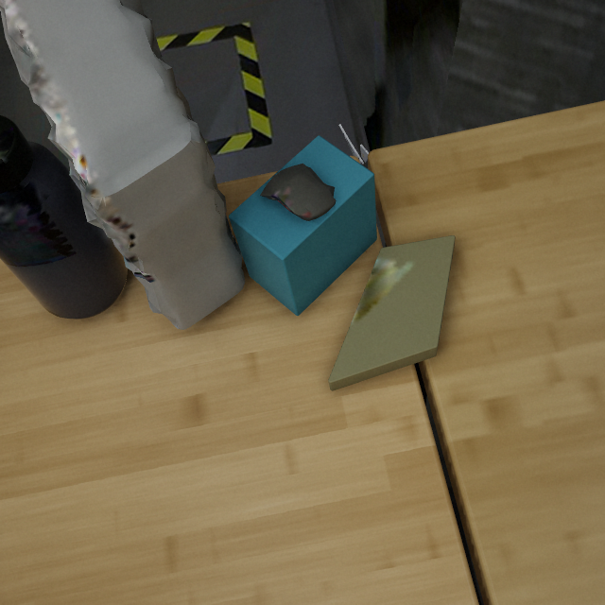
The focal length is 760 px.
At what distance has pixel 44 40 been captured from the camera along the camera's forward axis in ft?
1.396

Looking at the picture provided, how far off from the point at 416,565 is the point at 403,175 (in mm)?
336

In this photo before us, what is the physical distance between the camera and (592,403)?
0.570 m

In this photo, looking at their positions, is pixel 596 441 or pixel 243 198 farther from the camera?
pixel 243 198

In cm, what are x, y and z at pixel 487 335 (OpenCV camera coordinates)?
(14.8, 2.6, 60.4)

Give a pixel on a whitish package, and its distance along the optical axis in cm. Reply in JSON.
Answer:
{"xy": [150, 152], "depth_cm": 43.8}

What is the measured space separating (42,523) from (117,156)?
30.4 centimetres

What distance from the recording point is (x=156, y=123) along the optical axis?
1.451 feet

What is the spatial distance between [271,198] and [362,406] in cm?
17.6

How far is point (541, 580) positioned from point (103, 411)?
35.3cm

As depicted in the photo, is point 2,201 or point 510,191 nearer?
point 2,201

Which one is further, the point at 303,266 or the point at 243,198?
the point at 243,198

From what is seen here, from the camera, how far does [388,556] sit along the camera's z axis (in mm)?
536

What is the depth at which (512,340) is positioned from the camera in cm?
60.0

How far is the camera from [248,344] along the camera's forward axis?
24.55 inches

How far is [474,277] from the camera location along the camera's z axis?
62.9cm

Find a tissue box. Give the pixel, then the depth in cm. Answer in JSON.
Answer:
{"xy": [306, 233], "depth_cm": 55.2}

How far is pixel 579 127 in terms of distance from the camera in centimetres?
68.6

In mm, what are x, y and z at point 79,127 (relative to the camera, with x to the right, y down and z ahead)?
(-124, -98, 422)
